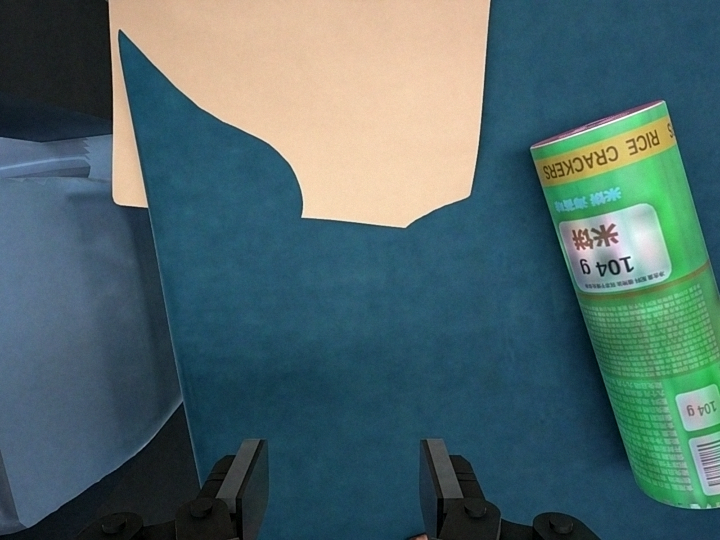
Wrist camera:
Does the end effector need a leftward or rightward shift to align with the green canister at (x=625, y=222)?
right
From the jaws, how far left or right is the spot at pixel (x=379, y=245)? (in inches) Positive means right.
0.6
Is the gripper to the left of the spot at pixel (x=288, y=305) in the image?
No.
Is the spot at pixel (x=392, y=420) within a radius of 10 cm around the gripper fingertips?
No.
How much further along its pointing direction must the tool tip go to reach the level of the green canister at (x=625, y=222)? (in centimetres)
10.0
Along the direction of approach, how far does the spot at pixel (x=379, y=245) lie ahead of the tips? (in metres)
0.163
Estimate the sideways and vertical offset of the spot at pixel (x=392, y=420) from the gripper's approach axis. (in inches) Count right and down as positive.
[1.0, 2.1]
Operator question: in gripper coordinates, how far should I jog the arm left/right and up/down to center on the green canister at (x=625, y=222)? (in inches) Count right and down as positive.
[5.0, -2.8]
